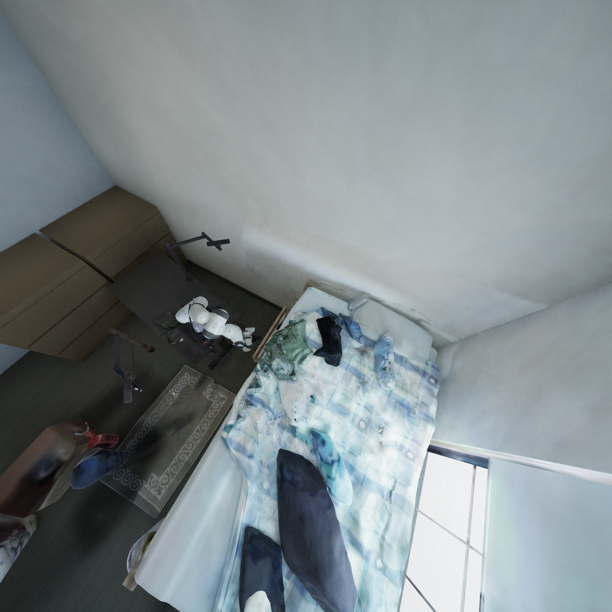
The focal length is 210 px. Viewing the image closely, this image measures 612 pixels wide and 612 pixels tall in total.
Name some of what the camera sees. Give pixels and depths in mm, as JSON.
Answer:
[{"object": "green crumpled cloth", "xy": [288, 356], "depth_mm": 1501}, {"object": "pillow", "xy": [371, 312], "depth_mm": 1753}]

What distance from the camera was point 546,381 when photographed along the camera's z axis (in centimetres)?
104.6

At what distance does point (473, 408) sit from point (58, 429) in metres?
3.20

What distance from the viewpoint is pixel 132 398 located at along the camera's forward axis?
2.23 m

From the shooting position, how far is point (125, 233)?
6.646 feet

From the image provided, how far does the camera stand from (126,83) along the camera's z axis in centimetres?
128.0

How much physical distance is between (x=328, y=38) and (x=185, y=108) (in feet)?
3.07

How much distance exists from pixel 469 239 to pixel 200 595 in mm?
2284

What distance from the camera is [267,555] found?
1.07 m

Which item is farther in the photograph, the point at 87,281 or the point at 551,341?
the point at 87,281

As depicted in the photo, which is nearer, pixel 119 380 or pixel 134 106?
pixel 134 106

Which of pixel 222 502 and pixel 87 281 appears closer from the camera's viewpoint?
pixel 222 502

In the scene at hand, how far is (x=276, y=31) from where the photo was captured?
0.83 metres

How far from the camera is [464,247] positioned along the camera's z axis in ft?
3.85

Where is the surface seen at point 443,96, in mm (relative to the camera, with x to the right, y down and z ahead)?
(508, -775, 775)

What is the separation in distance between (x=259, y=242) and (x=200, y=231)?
798mm

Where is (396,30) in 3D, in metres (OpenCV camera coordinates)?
(0.305, -0.929, 0.707)

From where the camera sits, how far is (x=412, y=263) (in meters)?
1.40
